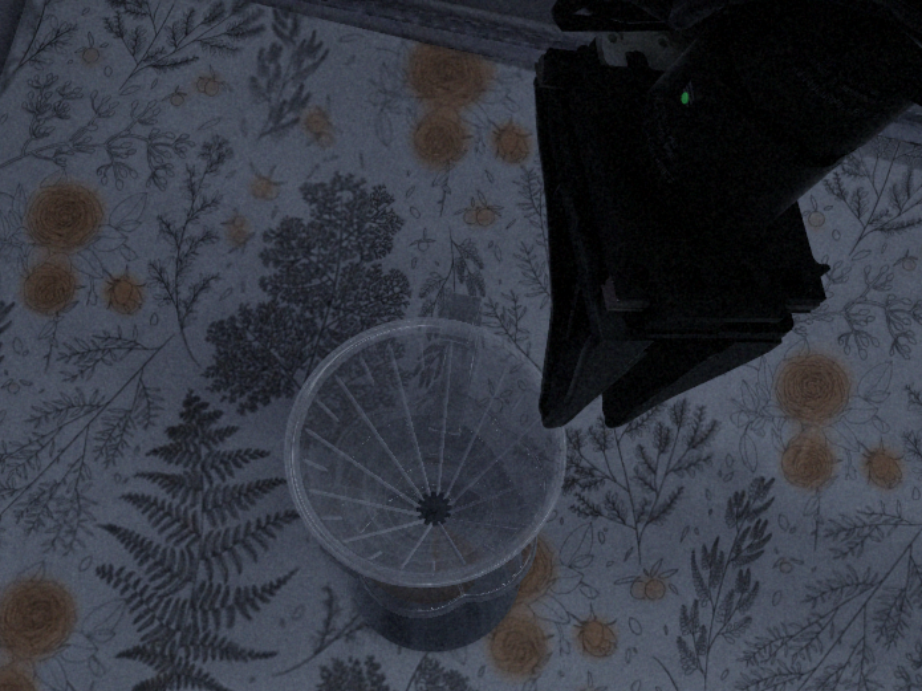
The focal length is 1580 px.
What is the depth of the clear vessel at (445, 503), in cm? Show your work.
True size ≈ 12.4 cm
Edge pixels: (369, 329), (488, 599)
Size in the image = sqrt((488 - 369)^2 + (599 - 329)^2) = 295 px
Distance = focal length * true size / size in the image = 1580 * 12.4 / 295 = 66.4 cm
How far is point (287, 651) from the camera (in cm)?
78.3
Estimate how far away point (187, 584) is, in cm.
79.1
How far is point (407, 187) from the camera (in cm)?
85.3
